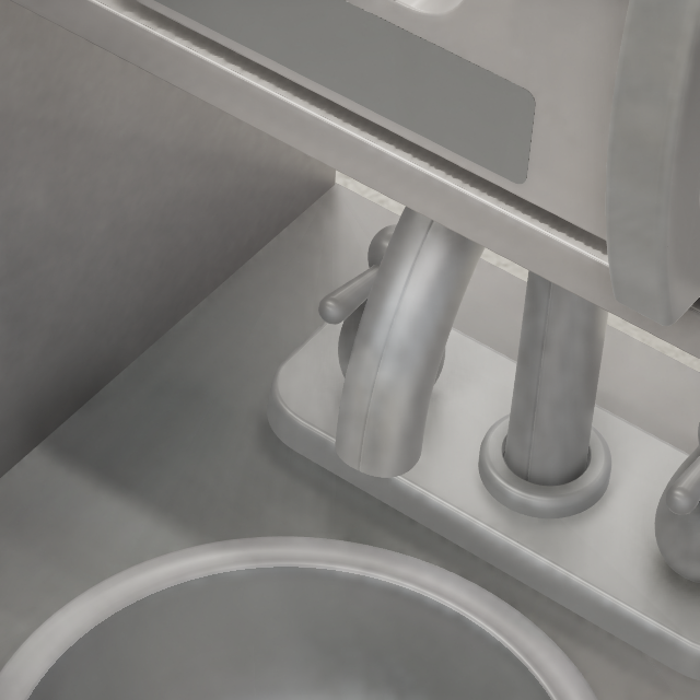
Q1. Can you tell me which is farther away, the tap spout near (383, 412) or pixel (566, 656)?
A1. pixel (566, 656)

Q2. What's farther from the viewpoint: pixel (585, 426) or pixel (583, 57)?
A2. pixel (585, 426)

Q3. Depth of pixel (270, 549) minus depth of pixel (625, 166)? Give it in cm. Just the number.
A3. 28.8

